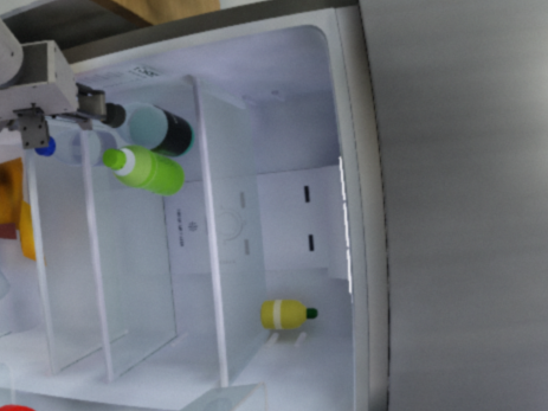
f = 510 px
1. What is the depth value of the spot at (5, 218)?
a: 98.9 cm
b: 46.0 cm
c: 212.3 cm
d: 455.7 cm
a
2. How much distance separates the camera from the spot at (504, 27)?
a: 19.9 cm
b: 43.8 cm
c: 29.5 cm
d: 64.8 cm
b
3. Let me know the depth of the spot at (520, 398).
a: 44.8 cm
b: 10.3 cm
c: 21.5 cm
d: 4.9 cm
a
4. If I'm looking through this camera, how far away is the spot at (438, 169)?
a: 45.4 cm
b: 4.3 cm
c: 9.5 cm
d: 20.8 cm
a
5. Guess how far the fridge shelf at (224, 107) is from the lens.
a: 52.7 cm
b: 81.0 cm
b
6. How far away does the spot at (376, 59) sit from the point where this was shot?
a: 79.0 cm
b: 134.3 cm
c: 228.1 cm
d: 46.5 cm
d
7. how far away is the spot at (536, 303) from the camera in this shot
a: 43.8 cm
b: 89.9 cm
a
8. From the spot at (504, 27), how far is the fridge shelf at (224, 107)?
a: 48.3 cm
b: 33.4 cm
c: 69.9 cm
d: 23.1 cm
a
